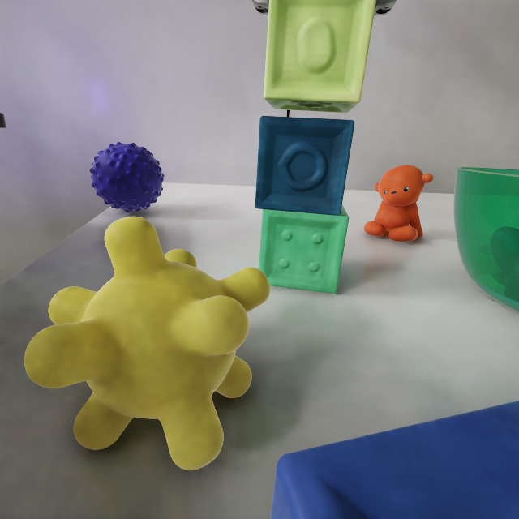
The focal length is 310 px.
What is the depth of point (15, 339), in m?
0.143
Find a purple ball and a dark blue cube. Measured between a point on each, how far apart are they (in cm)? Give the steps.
Purple ball: pixel (119, 177), depth ≈ 35.0 cm
Dark blue cube: pixel (299, 172), depth ≈ 18.5 cm
Gap in the image plane ≈ 18.9 cm
Depth gap = 35.0 - 18.5 = 16.5 cm
Straight-line distance = sqrt(gap in the image plane^2 + depth gap^2) = sqrt(18.9^2 + 16.5^2) = 25.1 cm
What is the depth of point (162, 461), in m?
0.093
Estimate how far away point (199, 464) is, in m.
0.077
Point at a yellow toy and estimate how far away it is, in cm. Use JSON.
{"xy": [147, 366], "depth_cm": 7.8}
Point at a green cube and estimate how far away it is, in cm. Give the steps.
Pixel: (290, 257)
Edges: (260, 243), (343, 249)
Span in the image = sqrt((343 - 260)^2 + (249 - 243)^2) = 83 px
Physical span ≈ 5.4 cm
Distance = focal length * physical span / span in the image = 310 * 5.4 / 83 = 20.2 cm
